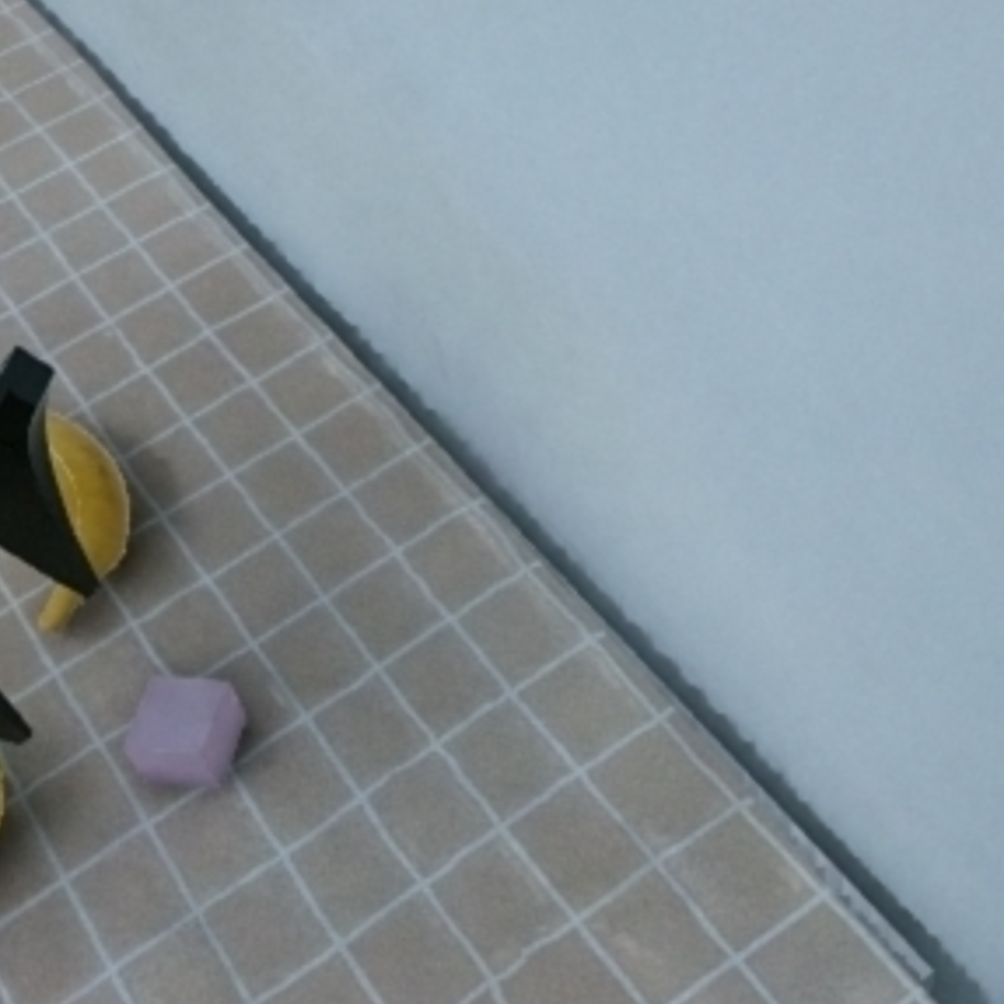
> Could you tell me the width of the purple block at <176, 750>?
That'd be about 1.8 in.
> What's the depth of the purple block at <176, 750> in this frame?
About 25.6 in.
